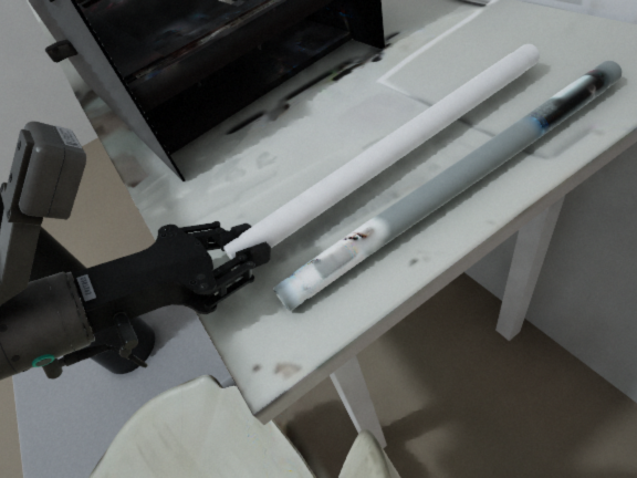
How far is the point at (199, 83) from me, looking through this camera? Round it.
61 centimeters.
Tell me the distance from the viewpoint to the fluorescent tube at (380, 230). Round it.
35 centimeters.
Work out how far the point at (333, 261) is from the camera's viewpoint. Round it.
34 centimeters.
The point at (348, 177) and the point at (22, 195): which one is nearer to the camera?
The point at (22, 195).
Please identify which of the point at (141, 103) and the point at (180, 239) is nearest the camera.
The point at (180, 239).
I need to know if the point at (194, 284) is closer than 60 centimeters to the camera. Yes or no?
Yes.
